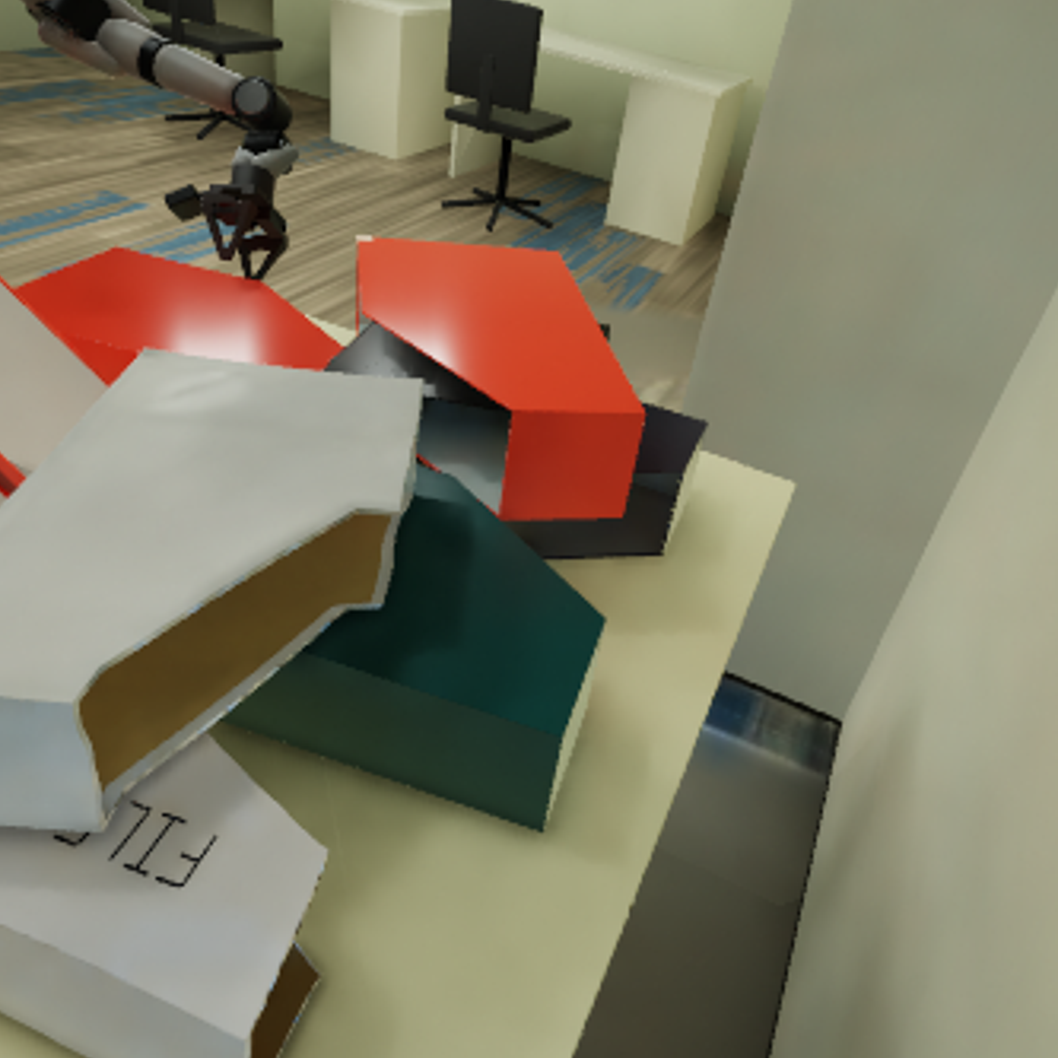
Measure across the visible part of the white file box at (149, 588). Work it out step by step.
True span ~ 19.4 cm
Opposite edges: (30, 476), (256, 689)
Span in pixels = sqrt((256 - 30)**2 + (689 - 476)**2) = 311 px
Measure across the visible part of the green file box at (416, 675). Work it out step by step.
True span ~ 24.4 cm
Opposite edges: (381, 777), (478, 499)
Span in pixels = sqrt((478 - 381)**2 + (777 - 499)**2) = 294 px
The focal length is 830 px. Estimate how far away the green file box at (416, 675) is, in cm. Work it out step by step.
Distance from the camera = focal length * true span / span in pixels = 830 * 24.4 / 294 = 68.9 cm
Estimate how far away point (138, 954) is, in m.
0.415
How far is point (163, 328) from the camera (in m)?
0.952
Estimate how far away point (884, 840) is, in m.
1.035
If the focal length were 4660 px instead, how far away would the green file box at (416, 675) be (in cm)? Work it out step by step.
Distance from the camera = focal length * true span / span in pixels = 4660 * 24.4 / 294 = 386.7 cm
